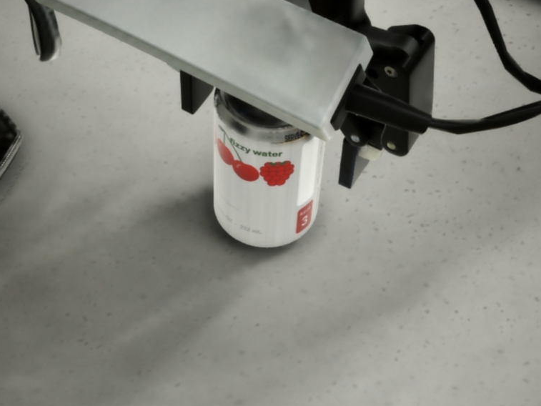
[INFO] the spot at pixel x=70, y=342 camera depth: 651mm
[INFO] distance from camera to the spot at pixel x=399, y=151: 581mm
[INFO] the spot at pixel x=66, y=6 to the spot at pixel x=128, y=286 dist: 229mm
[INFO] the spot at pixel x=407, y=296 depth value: 675mm
